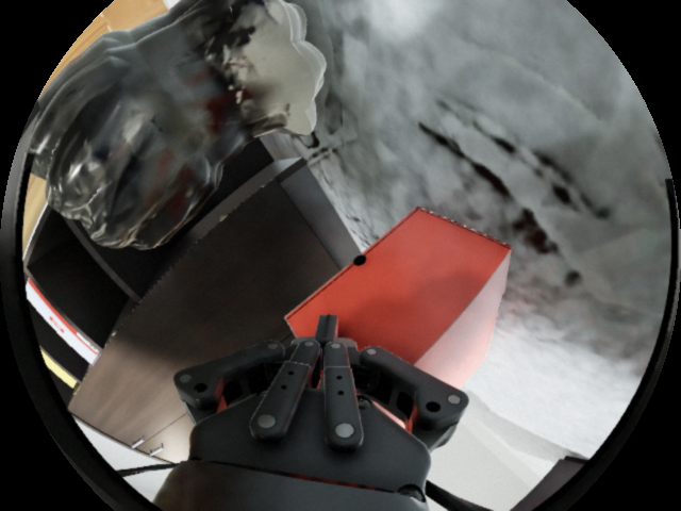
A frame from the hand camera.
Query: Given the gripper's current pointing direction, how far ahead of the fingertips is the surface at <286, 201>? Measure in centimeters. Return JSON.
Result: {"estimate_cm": 29.6}
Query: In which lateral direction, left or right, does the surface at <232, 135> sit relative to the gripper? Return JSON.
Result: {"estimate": "left"}
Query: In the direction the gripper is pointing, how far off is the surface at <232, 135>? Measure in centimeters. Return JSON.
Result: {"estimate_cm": 6.6}
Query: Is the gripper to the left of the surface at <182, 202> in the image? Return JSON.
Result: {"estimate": false}
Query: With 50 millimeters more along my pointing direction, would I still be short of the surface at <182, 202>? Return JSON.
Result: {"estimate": false}
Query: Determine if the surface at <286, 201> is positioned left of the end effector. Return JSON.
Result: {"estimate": true}
